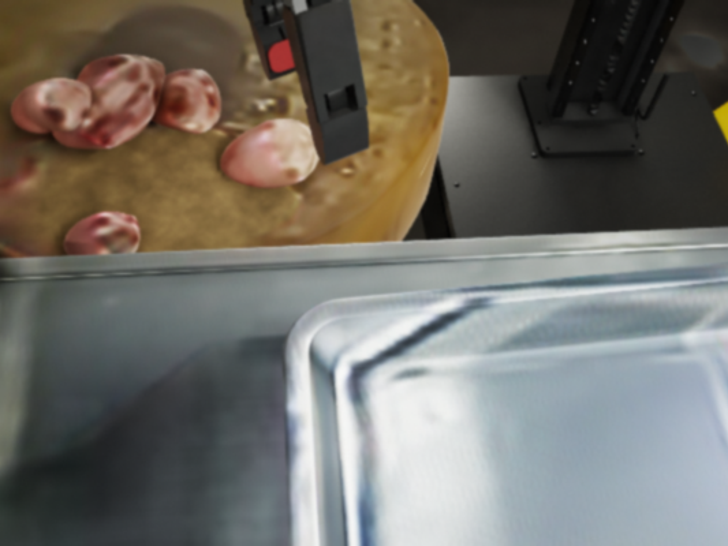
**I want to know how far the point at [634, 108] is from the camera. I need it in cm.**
140.1 cm.

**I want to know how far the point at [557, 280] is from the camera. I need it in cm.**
53.5 cm.

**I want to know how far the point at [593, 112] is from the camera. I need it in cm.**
140.4 cm.

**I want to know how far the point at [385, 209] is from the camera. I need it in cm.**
87.4 cm.

